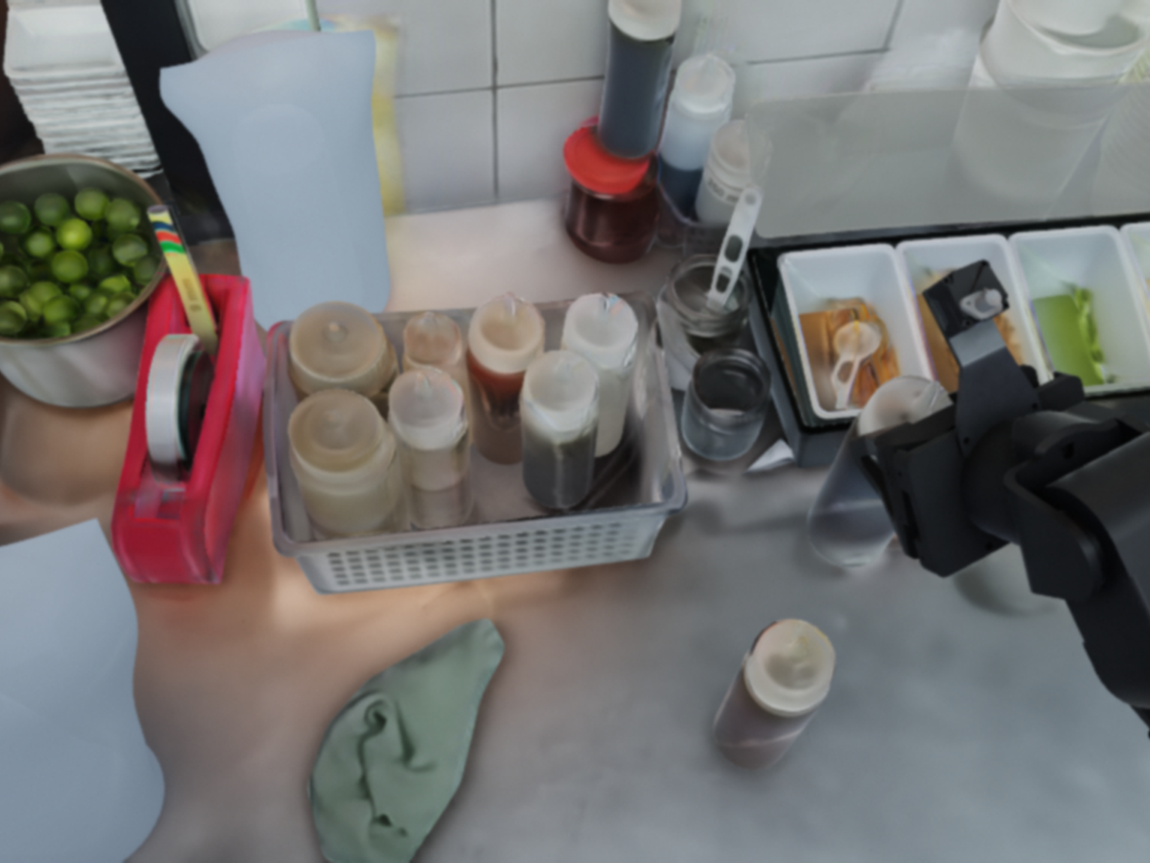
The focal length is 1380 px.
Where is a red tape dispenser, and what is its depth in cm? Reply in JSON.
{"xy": [174, 475], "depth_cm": 90.7}
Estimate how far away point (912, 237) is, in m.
1.04
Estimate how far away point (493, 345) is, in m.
0.88
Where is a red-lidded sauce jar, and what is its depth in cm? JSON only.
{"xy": [610, 232], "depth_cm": 107.7}
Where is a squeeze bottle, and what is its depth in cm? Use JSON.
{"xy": [686, 126], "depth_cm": 101.1}
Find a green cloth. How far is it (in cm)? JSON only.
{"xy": [357, 800], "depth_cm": 87.3}
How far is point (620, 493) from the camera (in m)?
1.01
